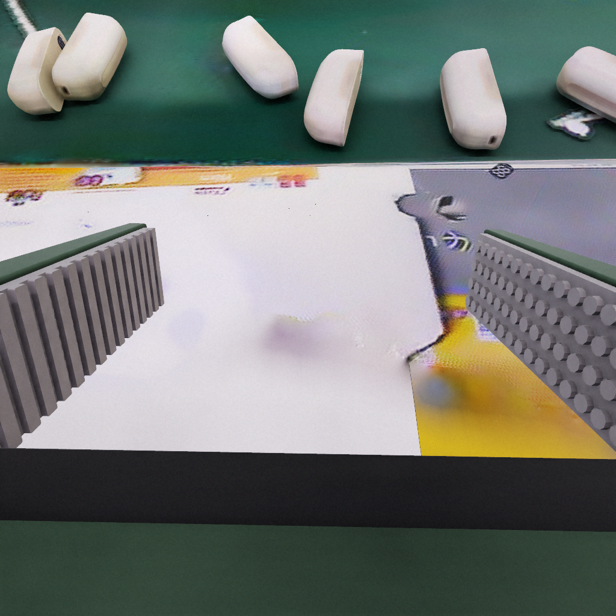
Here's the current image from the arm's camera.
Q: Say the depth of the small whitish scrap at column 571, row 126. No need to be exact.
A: Roughly 0.35 metres from the viewpoint.
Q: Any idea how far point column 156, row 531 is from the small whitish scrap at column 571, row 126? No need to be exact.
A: ~0.45 metres
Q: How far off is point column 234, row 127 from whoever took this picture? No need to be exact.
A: Roughly 0.36 metres.
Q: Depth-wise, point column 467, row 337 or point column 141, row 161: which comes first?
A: Point column 467, row 337 is the nearer one.
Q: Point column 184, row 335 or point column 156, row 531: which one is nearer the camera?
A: Going with point column 156, row 531.
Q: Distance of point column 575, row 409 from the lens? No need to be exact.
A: Somewhere near 0.07 metres.
